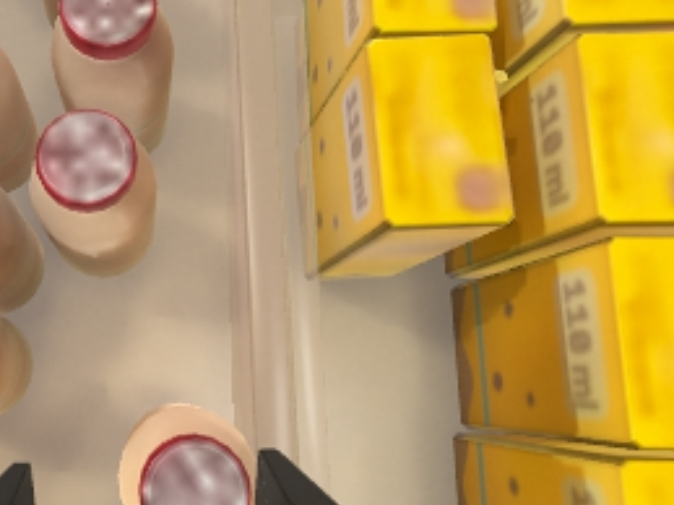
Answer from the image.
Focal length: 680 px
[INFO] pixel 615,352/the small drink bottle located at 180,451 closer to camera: small drink bottle located at 180,451
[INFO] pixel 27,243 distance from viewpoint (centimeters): 18.7
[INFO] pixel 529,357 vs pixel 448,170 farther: pixel 529,357
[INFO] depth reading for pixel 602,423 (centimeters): 18.7
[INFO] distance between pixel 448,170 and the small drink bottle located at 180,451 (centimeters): 9.2
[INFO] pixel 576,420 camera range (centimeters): 19.7
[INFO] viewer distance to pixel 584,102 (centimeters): 19.3
